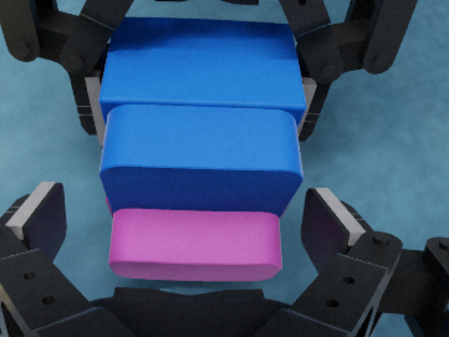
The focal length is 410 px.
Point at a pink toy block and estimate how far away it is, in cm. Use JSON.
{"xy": [153, 243], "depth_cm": 12.8}
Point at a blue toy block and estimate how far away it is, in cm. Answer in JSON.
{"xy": [224, 86], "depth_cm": 12.3}
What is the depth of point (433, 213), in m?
0.188
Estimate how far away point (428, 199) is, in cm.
19.2
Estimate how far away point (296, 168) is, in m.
0.112
